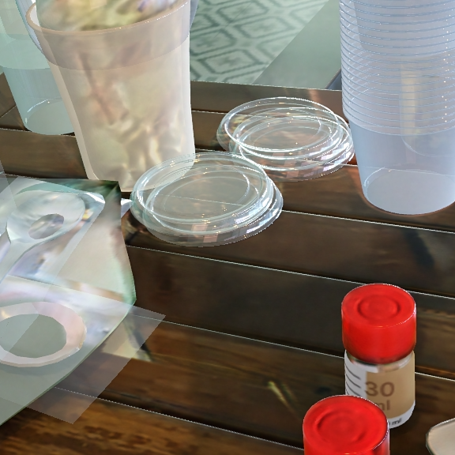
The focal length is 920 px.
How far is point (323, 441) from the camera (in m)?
0.273
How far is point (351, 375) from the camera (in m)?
0.335
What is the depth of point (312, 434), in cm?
27.6
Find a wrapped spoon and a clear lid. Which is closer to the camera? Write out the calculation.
Wrapped spoon: at (49, 351), depth ≈ 38.1 cm
Clear lid: at (302, 123), depth ≈ 51.7 cm
Depths: 38.1 < 51.7
Closer to the camera: wrapped spoon
